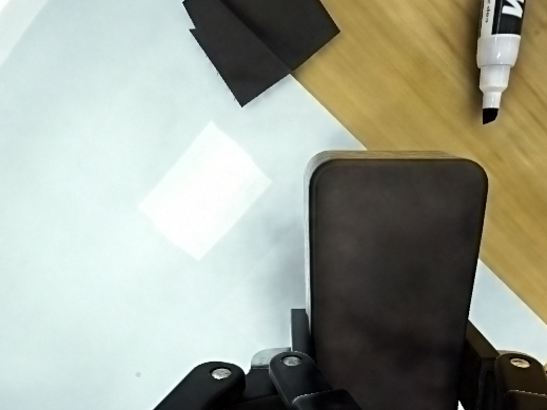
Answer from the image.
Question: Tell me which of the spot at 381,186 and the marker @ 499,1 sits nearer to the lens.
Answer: the spot at 381,186

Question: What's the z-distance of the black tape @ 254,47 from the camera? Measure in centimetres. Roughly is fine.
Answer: around 20 cm

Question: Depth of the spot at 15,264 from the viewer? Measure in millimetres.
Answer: around 222 mm

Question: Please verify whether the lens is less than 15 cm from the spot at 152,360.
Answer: no

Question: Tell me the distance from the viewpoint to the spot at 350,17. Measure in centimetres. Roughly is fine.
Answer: around 21 cm

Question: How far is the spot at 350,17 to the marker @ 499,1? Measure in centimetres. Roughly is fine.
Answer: around 6 cm

